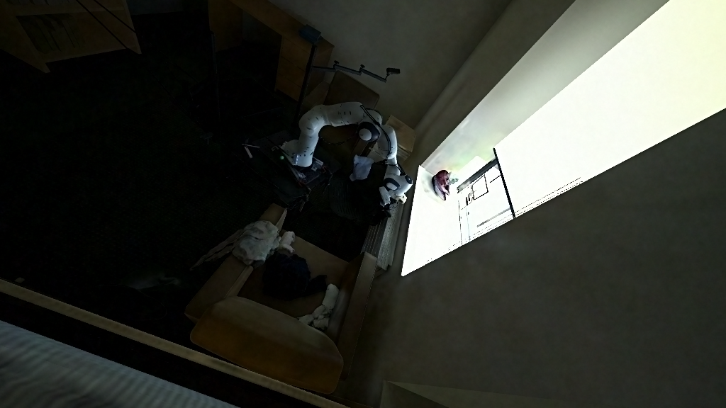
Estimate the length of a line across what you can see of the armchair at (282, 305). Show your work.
Physical size: about 78.6 cm
Edge pixels: (203, 285), (360, 326)
Apparent size = sqrt((360 - 203)^2 + (326 - 285)^2) = 162 px
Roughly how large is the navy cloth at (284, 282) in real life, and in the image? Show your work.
Physical size: about 27.7 cm
Edge pixels: (279, 299), (293, 254)
Apparent size = sqrt((293 - 279)^2 + (299 - 254)^2) = 47 px
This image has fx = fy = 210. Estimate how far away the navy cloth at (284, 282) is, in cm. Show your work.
Distance = focal length * physical size / apparent size = 210 * 27.7 / 47 = 123.8 cm
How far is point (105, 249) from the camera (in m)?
1.367
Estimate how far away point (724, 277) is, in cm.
36.2
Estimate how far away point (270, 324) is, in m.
0.874
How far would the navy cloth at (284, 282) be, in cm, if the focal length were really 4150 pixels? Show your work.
Distance = focal length * physical size / apparent size = 4150 * 27.7 / 47 = 2445.9 cm
